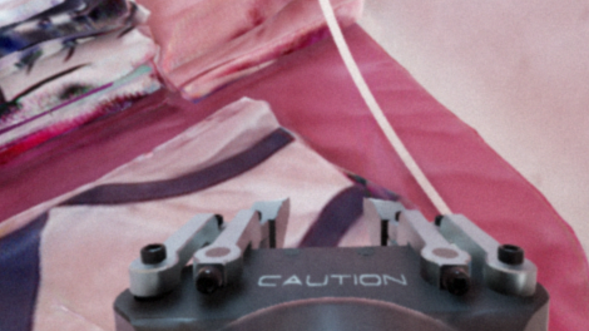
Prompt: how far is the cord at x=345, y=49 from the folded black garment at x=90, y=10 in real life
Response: Around 0.186 meters.

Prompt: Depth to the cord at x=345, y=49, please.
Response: Around 0.238 meters.

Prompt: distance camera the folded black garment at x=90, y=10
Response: Around 0.271 meters.

